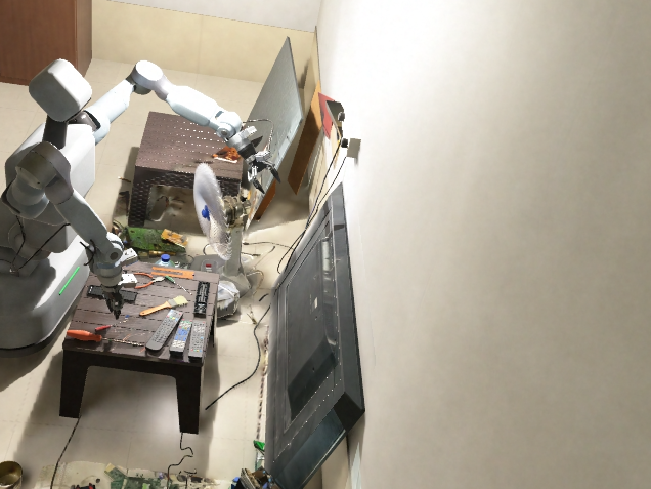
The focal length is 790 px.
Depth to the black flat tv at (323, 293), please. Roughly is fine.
2.6 m.
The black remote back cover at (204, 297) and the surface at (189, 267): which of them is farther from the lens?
The surface at (189, 267).
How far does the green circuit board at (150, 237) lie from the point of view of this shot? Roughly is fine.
3.4 m.
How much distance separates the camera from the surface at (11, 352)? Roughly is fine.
2.8 m.
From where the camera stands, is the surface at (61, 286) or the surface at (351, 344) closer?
The surface at (351, 344).
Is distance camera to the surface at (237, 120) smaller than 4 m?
Yes.
